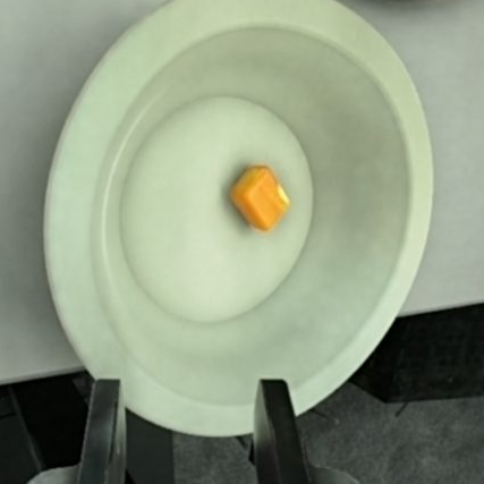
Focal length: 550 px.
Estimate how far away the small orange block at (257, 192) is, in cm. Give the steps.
True span ≈ 2.3 cm
Edges: (244, 174), (277, 221)
Apparent span = √((277 - 244)² + (221 - 174)²) = 57 px
Depth = focal length × true span / apparent span = 550 × 2.3 / 57 = 22.2 cm
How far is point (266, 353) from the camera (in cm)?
22.9
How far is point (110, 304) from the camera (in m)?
0.18
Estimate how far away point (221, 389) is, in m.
0.21
